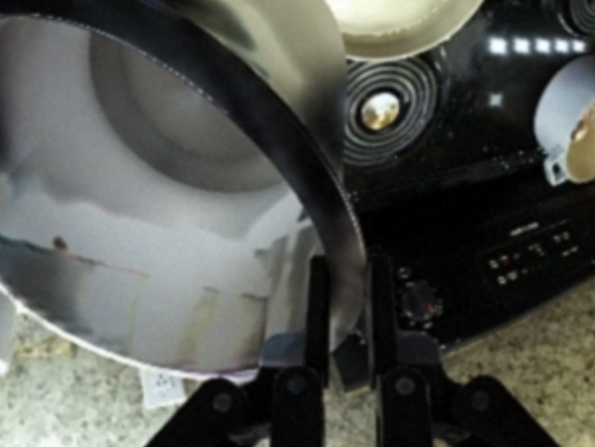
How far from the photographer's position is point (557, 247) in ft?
1.835

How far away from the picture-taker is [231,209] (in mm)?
296

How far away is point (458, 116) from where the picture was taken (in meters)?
0.589

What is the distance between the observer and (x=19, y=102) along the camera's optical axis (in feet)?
0.556

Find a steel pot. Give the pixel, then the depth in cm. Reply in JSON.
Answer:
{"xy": [156, 164], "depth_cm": 30.0}

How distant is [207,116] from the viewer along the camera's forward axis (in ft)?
0.919

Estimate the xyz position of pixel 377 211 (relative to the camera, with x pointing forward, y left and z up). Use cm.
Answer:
(65.8, -13.6, 2.1)

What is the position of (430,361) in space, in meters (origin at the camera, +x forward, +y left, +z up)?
(0.096, -0.035, -0.037)

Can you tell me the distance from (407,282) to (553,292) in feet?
0.811

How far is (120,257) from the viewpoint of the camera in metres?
0.244

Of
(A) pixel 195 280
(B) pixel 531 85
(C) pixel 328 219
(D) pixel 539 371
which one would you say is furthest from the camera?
(B) pixel 531 85

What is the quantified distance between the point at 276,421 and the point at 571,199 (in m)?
0.756

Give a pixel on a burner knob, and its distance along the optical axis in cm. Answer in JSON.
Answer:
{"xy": [419, 294], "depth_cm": 48.7}

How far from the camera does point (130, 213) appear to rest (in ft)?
0.873

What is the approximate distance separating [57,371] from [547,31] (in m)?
1.031

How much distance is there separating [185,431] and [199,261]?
0.185m

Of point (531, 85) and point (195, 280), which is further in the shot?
point (531, 85)

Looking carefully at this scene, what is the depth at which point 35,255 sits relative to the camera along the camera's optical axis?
0.638 ft

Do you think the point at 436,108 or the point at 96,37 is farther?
the point at 436,108
